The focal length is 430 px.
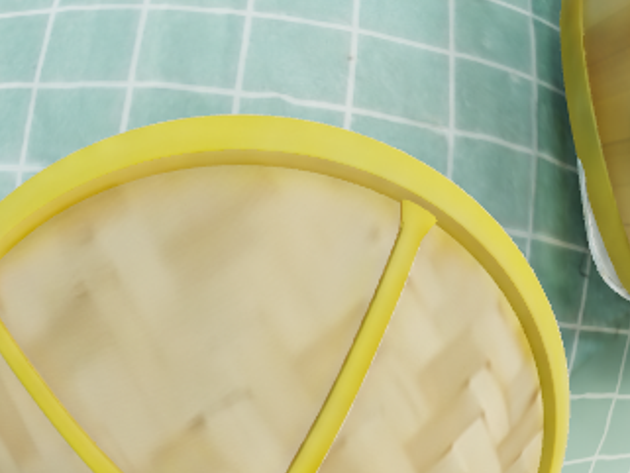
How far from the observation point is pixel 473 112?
0.187 meters

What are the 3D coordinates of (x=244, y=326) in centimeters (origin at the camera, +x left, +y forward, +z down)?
(1.7, 10.5, 2.2)

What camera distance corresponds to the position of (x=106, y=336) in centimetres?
10.1

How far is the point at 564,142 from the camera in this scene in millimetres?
199

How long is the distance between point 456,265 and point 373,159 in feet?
0.127

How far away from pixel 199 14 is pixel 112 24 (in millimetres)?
39

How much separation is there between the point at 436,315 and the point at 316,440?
0.048 metres

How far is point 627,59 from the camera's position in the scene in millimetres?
134

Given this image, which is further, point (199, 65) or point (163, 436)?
point (199, 65)

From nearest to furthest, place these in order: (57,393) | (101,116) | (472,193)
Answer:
(57,393)
(101,116)
(472,193)

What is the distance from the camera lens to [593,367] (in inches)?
8.00

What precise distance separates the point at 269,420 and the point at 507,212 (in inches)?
5.61

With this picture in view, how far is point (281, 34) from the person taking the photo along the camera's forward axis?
0.176 meters

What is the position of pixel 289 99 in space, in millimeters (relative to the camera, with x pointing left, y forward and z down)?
(10, 177, -58)

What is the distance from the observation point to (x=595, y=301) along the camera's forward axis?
0.664ft

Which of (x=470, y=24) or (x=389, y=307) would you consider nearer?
(x=389, y=307)

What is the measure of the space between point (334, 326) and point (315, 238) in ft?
0.077

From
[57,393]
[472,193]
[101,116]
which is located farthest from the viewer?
[472,193]

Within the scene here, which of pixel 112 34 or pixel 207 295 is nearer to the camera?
pixel 207 295

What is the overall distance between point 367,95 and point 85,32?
0.423 ft

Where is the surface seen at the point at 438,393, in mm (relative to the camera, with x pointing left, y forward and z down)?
(-36, 115, 44)

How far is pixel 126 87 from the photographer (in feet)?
0.540

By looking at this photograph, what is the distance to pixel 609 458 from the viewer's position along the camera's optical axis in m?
0.207
